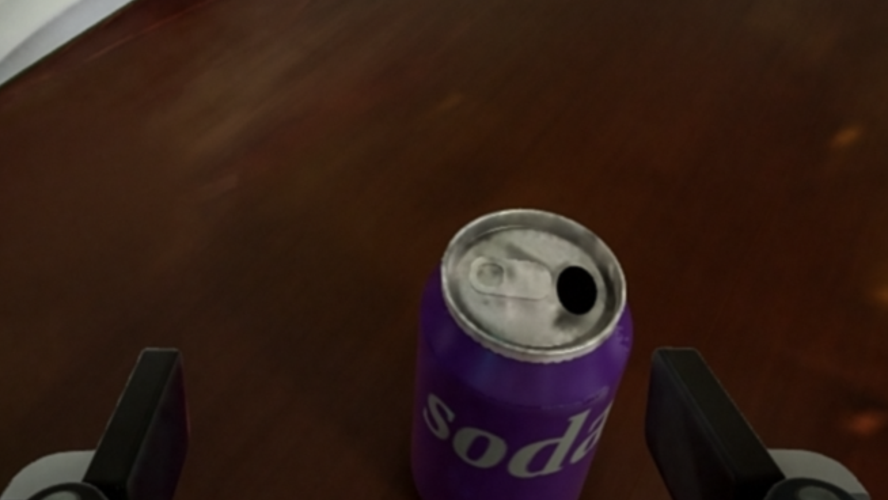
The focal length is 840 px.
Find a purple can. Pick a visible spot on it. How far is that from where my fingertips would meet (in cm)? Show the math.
Where the fingertips would meet: pixel (415, 354), depth ≈ 16.9 cm
Purple can: pixel (527, 457), depth ≈ 25.5 cm
Ahead = object depth - fingertip depth = 25.5 - 16.9 = 8.6 cm
Right of the fingertips ≈ 3.9 cm
Down from the fingertips ≈ 5.4 cm
Straight-line distance = sqrt(ahead^2 + right^2 + down^2) = sqrt(8.6^2 + 3.9^2 + 5.4^2) = 10.9 cm
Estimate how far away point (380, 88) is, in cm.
51.9
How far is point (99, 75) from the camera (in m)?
0.529
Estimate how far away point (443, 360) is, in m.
0.247
